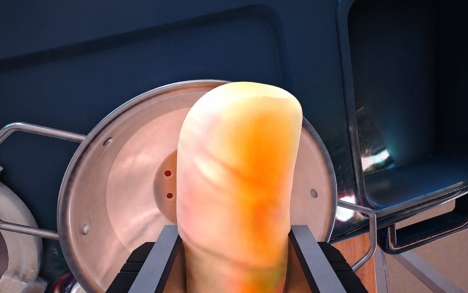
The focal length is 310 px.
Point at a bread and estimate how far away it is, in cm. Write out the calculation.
Location: (235, 249)
Endpoints: (176, 183), (290, 195)
Apparent size = sqrt((290 - 176)^2 + (195 - 183)^2) = 115 px
Physical size: about 3.0 cm
Distance = focal length * physical size / apparent size = 310 * 3.0 / 115 = 8.1 cm
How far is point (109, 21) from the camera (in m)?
0.114
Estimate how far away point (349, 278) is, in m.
0.070
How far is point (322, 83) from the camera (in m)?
0.138
